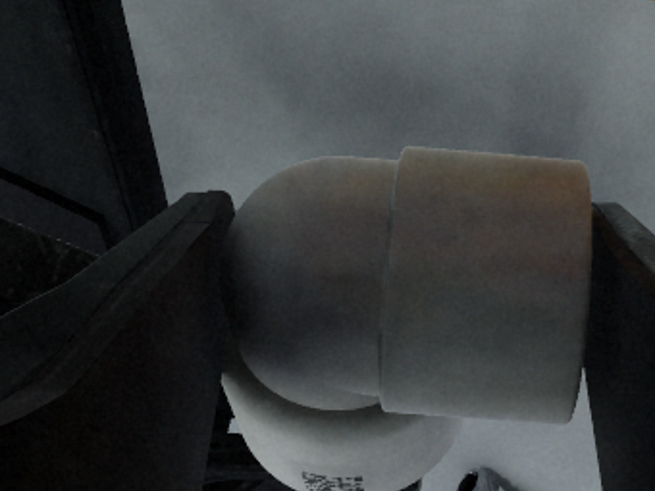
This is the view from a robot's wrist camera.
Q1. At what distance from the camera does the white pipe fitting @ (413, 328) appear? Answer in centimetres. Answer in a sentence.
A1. The white pipe fitting @ (413, 328) has a depth from the camera of 12.0 centimetres.

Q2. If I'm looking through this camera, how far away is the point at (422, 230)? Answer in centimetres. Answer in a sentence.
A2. The camera is separated from the point at (422, 230) by 12.0 centimetres.

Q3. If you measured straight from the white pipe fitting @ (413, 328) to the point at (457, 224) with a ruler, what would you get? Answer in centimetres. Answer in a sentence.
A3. Measured point to point, the white pipe fitting @ (413, 328) and the point at (457, 224) are 1.3 centimetres apart.

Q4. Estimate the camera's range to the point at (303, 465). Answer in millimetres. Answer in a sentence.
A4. The distance from the camera to the point at (303, 465) is 149 millimetres.

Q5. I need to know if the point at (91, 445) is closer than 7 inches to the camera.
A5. Yep.

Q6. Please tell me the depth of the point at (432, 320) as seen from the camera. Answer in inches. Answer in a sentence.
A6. The camera sees the point at (432, 320) at a depth of 4.7 inches.

